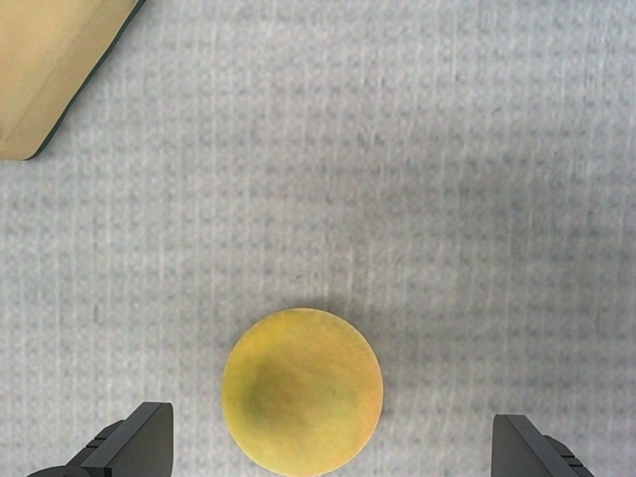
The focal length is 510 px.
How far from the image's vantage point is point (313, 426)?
172 millimetres

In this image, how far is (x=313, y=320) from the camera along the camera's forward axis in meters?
0.191

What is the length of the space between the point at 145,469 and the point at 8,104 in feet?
0.511

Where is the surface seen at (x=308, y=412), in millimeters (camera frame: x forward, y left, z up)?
(171, 3, -58)

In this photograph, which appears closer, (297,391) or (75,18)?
(297,391)

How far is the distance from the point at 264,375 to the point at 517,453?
0.087 metres

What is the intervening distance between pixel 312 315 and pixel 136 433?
0.292 ft

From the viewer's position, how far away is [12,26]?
198 mm

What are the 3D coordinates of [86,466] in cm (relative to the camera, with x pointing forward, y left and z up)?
(10.2, 4.6, -4.5)

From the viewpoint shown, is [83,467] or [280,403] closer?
[83,467]

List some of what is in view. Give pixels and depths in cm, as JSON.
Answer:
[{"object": "yellow ball", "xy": [278, 387], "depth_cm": 17.3}]

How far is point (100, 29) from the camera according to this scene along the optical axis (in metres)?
0.207

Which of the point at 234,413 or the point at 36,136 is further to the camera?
the point at 36,136

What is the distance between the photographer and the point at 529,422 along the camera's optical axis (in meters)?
0.126

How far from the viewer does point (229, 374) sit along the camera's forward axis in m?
0.188

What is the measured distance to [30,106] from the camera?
202 millimetres

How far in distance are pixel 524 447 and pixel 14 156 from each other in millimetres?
217

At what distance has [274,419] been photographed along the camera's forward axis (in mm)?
172
